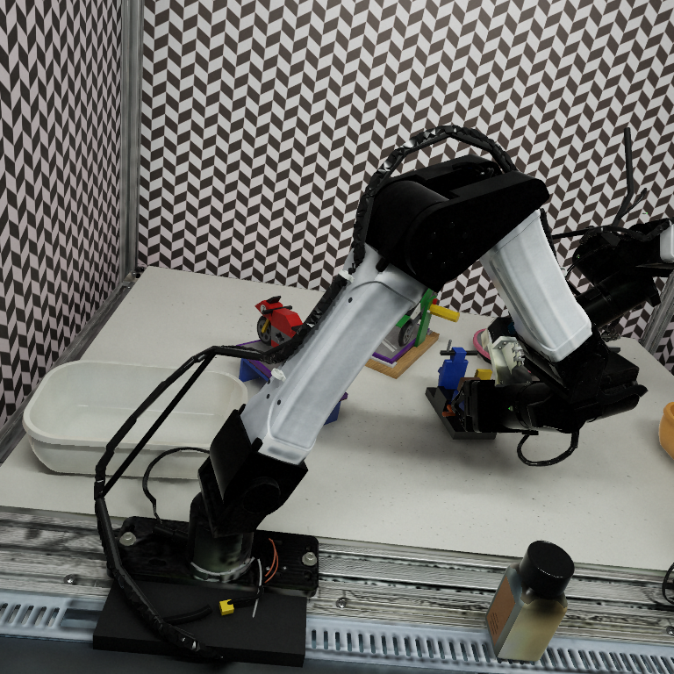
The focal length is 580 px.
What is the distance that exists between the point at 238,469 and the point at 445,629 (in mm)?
270

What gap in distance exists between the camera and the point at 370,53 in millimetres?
1079

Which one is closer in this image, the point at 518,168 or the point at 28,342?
the point at 28,342

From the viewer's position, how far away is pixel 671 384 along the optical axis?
1145 mm

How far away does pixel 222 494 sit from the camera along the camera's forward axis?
1.624ft

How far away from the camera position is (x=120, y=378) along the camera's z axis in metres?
0.760

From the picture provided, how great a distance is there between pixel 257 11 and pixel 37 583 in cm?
97.1

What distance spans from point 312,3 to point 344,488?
0.854 metres

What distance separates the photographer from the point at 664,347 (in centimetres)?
133.6

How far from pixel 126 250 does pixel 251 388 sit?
1.739 ft

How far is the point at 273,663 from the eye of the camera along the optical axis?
0.503 meters

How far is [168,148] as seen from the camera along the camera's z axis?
1.144 meters

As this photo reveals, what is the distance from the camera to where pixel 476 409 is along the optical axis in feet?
2.361

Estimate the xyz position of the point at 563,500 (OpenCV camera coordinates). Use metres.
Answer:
(0.302, 0.218, 0.766)

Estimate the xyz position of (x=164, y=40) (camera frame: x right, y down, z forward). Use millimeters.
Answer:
(-317, -544, 1057)

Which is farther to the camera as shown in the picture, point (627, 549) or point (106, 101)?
point (106, 101)

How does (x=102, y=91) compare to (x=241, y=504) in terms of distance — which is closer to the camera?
(x=241, y=504)
